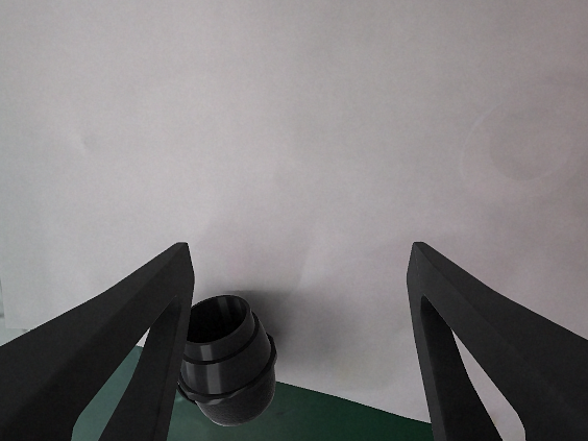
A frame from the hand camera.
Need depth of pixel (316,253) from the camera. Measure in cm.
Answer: Around 21.3 cm
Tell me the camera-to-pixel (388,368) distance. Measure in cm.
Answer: Around 25.1 cm
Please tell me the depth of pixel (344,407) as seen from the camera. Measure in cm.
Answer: Around 27.8 cm
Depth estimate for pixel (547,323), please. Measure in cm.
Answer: Around 7.0 cm
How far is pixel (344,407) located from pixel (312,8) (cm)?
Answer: Around 23.4 cm
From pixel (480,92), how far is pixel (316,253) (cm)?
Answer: Around 10.2 cm
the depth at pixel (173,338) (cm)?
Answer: Around 10.5 cm
